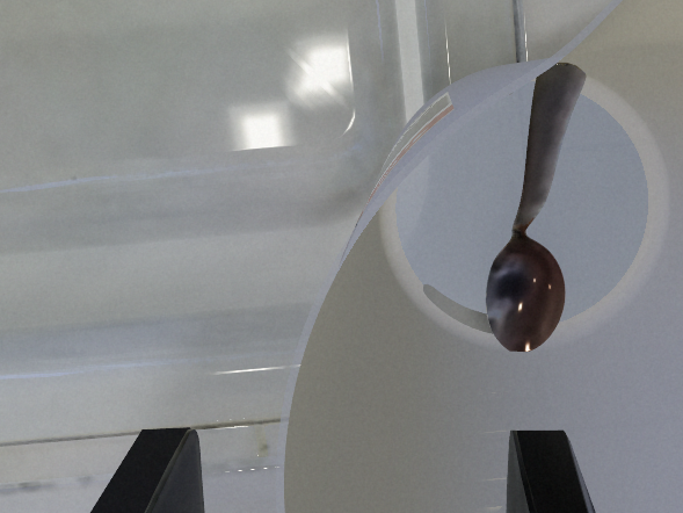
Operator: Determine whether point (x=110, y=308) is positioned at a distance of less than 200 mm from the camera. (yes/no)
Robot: No
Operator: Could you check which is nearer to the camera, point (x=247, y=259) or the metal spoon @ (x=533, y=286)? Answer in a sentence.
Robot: Between point (x=247, y=259) and the metal spoon @ (x=533, y=286), the one closer to the camera is the metal spoon @ (x=533, y=286).
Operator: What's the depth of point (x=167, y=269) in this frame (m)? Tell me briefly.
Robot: Looking through the camera, point (x=167, y=269) is about 0.438 m away.
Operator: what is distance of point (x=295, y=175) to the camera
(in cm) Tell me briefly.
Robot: The z-distance from the camera to point (x=295, y=175) is 52.1 cm.
